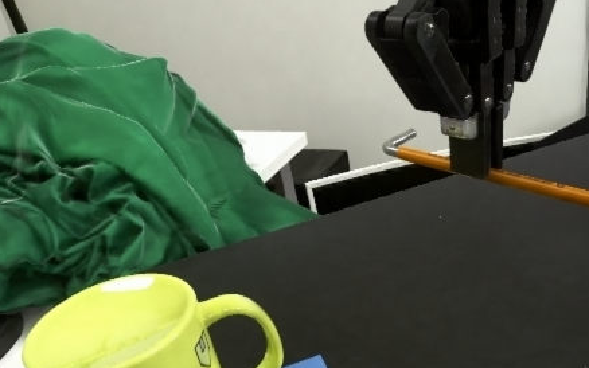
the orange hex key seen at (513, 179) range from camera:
30 cm.
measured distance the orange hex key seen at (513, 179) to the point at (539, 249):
30 cm.
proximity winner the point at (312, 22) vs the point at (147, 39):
The point at (312, 22).
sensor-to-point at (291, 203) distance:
87 cm.
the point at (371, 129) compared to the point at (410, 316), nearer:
The point at (410, 316).
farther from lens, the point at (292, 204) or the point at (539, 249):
The point at (292, 204).
